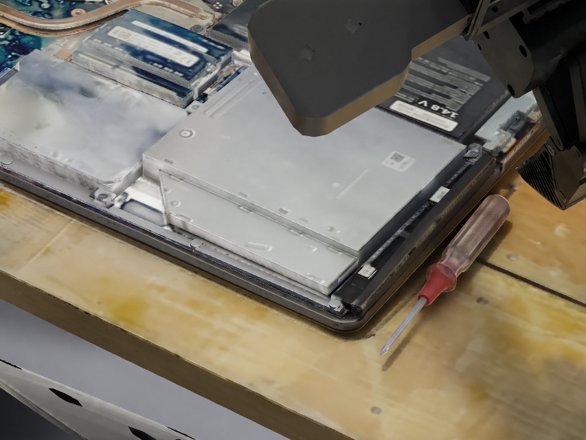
**Question:** Is the shiny silver hard drive at (108, 116) more distant from the camera than 160 centimeters? Yes or no?
**Answer:** No.

**Question:** How far from the shiny silver hard drive at (108, 116) is the silver optical drive at (330, 215)? Use centimetres.
**Answer:** Roughly 13.7 centimeters.

**Question:** How far is point (331, 426) located from point (583, 268)? Use centimetres.
**Answer:** About 16.6 centimeters apart.

**Question:** please estimate depth for point (583, 268)
Use centimetres.
**Answer:** Estimated at 106.8 centimeters.

**Question:** Report the depth value at point (8, 211). Use centimetres.
**Answer:** I'd estimate 109.1 centimeters.

**Question:** Measure how far point (140, 220) and point (277, 93) are from each other. Use centimetres.
**Answer:** Close to 28.3 centimeters.

**Question:** Estimate the camera's range to the silver optical drive at (330, 215). Use centimetres.
**Answer:** It's roughly 105.9 centimeters from the lens.

**Question:** How far off is point (331, 426) from whoever took this picture? Use centimetres.
**Answer:** It's roughly 98.0 centimeters from the lens.

